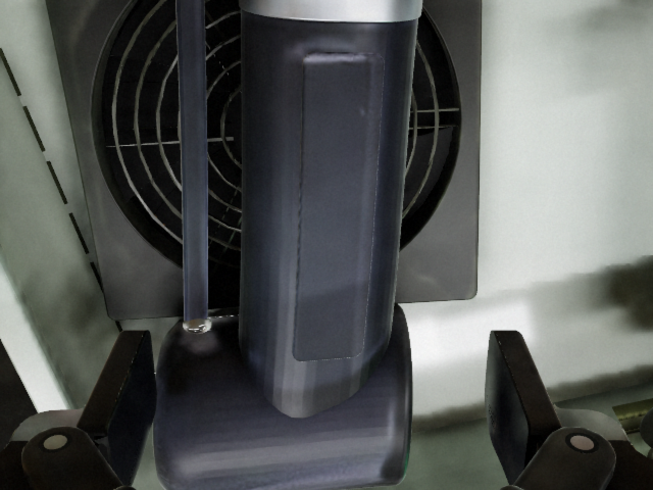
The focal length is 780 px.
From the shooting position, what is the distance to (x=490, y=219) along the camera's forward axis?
0.266m

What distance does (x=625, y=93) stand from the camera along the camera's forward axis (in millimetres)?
249

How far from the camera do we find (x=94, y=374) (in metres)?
0.254

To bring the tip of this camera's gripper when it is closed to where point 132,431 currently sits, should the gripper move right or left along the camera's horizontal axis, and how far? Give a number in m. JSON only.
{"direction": "left", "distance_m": 0.038}

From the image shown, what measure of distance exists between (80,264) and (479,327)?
0.142m

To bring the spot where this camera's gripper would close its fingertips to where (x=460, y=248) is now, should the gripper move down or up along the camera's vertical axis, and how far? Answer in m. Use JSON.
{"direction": "up", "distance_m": 0.023}

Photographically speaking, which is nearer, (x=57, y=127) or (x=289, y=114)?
(x=289, y=114)

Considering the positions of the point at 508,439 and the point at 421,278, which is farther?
the point at 421,278

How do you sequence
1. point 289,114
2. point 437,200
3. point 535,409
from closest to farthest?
point 535,409
point 289,114
point 437,200

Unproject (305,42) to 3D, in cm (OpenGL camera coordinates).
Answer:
(-0.5, 4.9, -18.9)

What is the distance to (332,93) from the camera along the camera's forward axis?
0.633 feet

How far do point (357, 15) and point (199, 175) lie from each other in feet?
0.210

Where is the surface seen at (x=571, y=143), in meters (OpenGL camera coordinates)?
(0.080, 0.033, -0.256)

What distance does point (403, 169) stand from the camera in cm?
21.5

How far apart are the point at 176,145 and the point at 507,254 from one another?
118mm

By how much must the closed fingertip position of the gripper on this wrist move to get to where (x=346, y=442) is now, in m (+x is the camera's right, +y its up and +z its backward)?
(0.008, -0.035, -0.042)

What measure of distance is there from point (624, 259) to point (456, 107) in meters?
0.086

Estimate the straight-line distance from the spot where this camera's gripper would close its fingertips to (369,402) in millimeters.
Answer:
49

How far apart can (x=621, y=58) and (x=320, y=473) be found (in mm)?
159

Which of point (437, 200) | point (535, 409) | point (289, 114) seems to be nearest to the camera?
point (535, 409)

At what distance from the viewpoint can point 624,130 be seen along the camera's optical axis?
0.254 m

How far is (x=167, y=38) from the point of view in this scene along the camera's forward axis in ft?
0.769

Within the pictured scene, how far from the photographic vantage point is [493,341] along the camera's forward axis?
0.576ft

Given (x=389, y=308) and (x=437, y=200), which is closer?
(x=389, y=308)

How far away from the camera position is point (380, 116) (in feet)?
0.650

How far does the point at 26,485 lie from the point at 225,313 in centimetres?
11.3

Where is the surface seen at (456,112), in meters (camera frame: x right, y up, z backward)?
(0.041, 0.041, -0.246)
